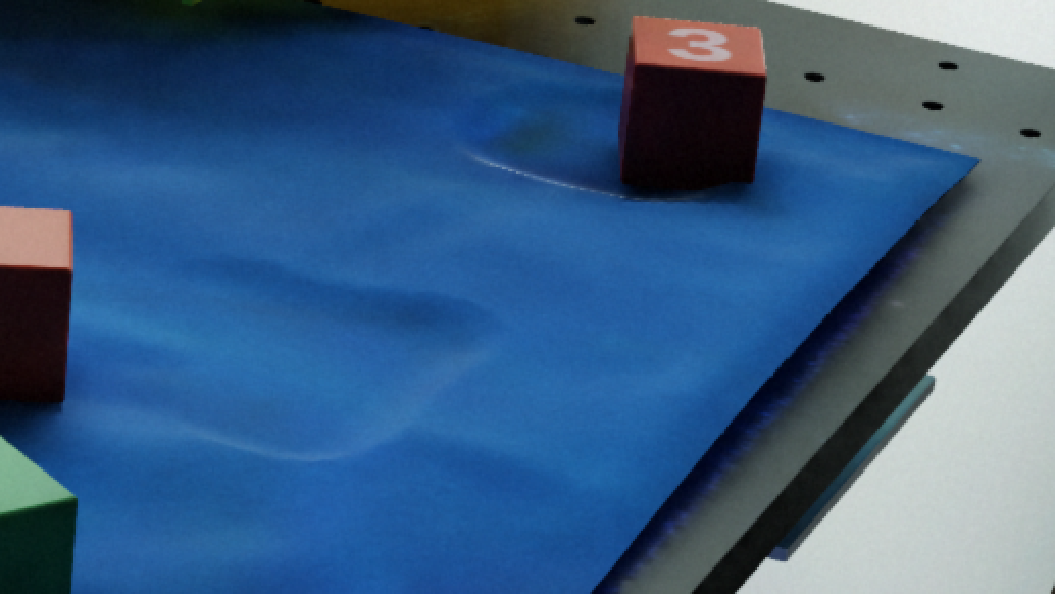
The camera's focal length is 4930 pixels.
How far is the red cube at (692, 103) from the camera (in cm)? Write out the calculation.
Actual span ~ 4.0 cm
Opposite edges: (684, 189), (700, 22)
Span in pixels = sqrt((700 - 684)**2 + (189 - 22)**2) = 168 px
Distance from the camera = focal length * actual span / span in pixels = 4930 * 4.0 / 168 = 117.4 cm
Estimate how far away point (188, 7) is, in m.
1.19
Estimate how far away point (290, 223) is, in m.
1.07
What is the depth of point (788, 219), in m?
1.09
